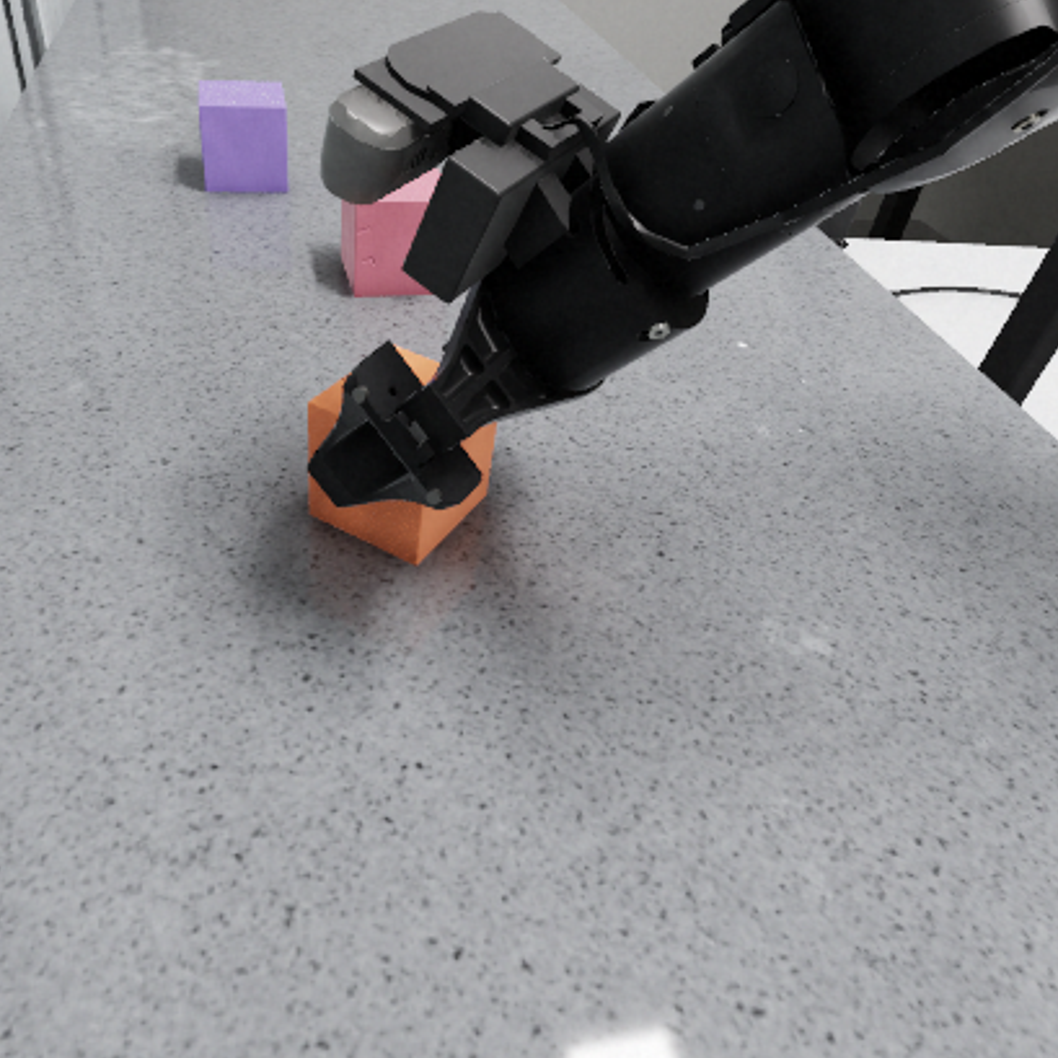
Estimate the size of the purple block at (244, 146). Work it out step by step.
Real span ≈ 8.2 cm
Endpoints: (244, 80), (244, 191)
Span in pixels = 191 - 80 = 111 px
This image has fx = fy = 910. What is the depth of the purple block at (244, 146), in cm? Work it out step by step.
Distance = focal length * real span / span in pixels = 910 * 8.2 / 111 = 67.2 cm
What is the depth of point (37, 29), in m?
1.008
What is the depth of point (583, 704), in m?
0.343
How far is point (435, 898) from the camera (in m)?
0.282
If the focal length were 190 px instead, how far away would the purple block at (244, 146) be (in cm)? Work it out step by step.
Distance = focal length * real span / span in pixels = 190 * 8.2 / 111 = 14.0 cm
